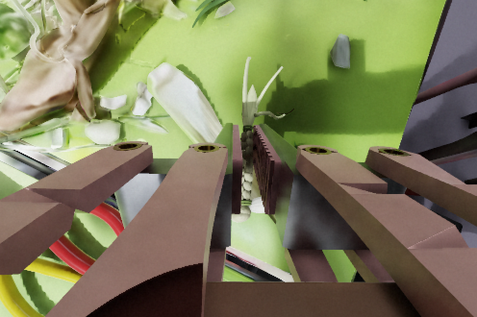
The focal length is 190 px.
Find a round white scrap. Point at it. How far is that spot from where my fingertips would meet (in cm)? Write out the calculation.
Where the fingertips would meet: at (245, 142), depth: about 10.9 cm
Round white scrap: at (105, 134), depth: about 17.2 cm
Forward = object depth - fingertip depth = 17.2 - 10.9 = 6.3 cm
Right of the fingertips: about -12.3 cm
Down from the fingertips: about -1.8 cm
Total distance = sqrt(forward^2 + right^2 + down^2) = sqrt(6.3^2 + (-12.3)^2 + (-1.8)^2) = 13.9 cm
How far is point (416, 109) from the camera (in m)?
1.075
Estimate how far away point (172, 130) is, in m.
0.183
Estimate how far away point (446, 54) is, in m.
1.129
